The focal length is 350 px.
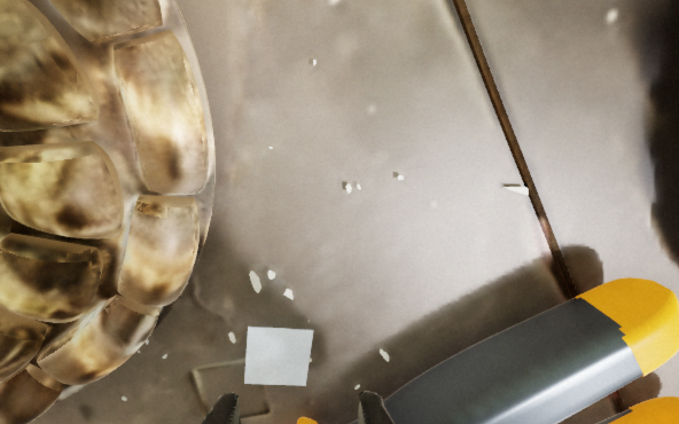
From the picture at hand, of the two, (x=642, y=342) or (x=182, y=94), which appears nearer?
(x=182, y=94)

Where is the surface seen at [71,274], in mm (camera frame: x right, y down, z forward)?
(-52, 12, 63)

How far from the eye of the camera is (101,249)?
6.9cm

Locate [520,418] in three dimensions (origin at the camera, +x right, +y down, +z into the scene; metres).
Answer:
(0.044, 0.051, 0.090)

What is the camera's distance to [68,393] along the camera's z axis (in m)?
0.08

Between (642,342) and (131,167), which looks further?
(642,342)

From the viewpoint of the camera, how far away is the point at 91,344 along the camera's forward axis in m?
0.07

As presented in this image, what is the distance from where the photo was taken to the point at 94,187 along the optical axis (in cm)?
5.6

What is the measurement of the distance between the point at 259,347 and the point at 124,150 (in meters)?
0.07

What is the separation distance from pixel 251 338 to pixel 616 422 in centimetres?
11.8

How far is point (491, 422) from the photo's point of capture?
0.09 meters

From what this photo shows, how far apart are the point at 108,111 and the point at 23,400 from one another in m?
0.07

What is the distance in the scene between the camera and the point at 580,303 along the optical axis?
101mm

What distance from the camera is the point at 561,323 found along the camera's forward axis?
0.322ft

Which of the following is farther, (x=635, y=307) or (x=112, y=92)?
(x=635, y=307)

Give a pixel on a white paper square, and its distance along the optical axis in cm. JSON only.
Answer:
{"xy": [288, 364], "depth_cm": 10.6}

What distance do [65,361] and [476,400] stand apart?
98 millimetres

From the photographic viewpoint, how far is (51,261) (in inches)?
2.41
